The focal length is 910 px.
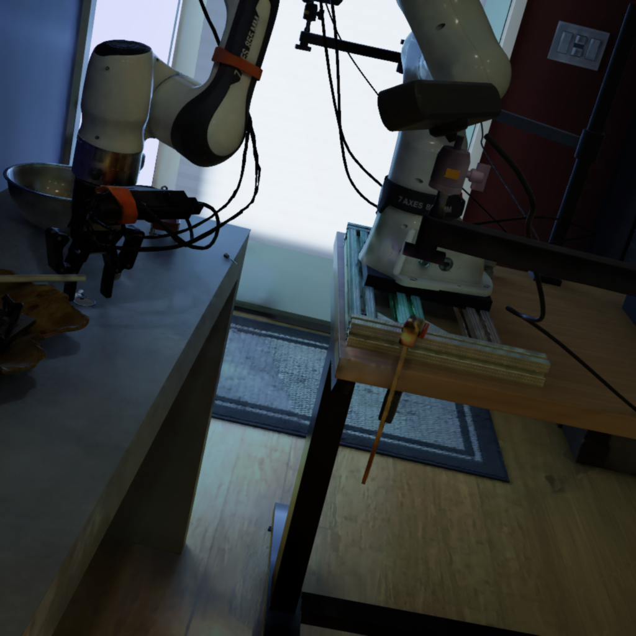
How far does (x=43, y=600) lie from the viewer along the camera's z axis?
2.486ft

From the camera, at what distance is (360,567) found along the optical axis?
83.57 inches

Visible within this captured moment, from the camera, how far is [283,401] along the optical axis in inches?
109.13

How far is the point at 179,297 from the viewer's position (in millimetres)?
1390

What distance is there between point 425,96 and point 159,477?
146.0cm

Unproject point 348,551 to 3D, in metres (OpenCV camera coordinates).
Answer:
(0.072, 0.555, 2.166)

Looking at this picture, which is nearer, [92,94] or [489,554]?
[92,94]

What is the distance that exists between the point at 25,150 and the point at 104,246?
80.4cm

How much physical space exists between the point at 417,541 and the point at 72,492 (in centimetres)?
151.4

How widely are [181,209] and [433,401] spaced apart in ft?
6.345

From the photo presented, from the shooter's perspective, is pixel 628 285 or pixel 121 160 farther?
pixel 121 160

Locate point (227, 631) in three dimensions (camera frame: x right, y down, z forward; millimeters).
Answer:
(-182, 631, 1833)

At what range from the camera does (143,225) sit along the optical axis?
5.445 feet

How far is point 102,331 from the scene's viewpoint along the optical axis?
1.225 m

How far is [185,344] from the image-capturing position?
4.089 feet

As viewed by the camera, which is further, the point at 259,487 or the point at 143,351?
the point at 259,487

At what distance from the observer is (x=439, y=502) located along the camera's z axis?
245.7 cm
